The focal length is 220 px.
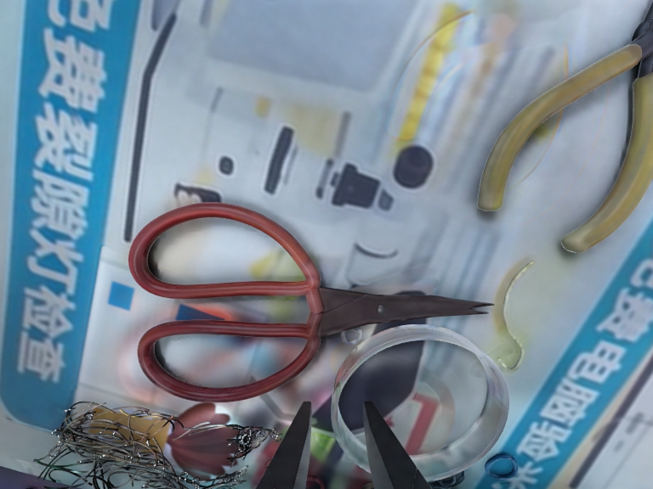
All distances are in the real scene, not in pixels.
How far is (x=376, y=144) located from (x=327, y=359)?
10.5 cm

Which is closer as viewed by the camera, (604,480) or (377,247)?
(377,247)

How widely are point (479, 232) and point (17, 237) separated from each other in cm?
21.3

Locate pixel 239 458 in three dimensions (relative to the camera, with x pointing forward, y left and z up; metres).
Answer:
(0.122, 0.048, -0.117)

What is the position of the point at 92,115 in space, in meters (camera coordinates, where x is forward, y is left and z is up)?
(0.091, 0.096, 0.053)

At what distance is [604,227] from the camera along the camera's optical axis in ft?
0.302

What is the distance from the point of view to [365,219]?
3.95 inches

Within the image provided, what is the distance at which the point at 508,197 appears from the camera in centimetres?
9.8

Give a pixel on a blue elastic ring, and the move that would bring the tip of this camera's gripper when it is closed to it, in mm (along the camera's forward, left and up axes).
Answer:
[514,469], offset (16, -102, -46)

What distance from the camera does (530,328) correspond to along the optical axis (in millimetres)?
111

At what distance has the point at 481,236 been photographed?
0.102m

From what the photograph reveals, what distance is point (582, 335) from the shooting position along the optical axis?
4.42 inches

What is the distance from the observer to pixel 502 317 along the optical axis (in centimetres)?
11.0

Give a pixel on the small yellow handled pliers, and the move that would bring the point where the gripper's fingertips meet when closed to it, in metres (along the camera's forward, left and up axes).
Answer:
(630,188), offset (-0.021, -0.117, 0.105)

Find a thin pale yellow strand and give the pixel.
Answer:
(530,262)

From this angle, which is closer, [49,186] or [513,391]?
[49,186]

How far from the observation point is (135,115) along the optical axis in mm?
91

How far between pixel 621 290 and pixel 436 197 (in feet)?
0.341

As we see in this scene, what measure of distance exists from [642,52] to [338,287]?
143 millimetres

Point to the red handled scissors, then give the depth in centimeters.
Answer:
(330,307), 10.4 centimeters

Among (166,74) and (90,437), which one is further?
(90,437)
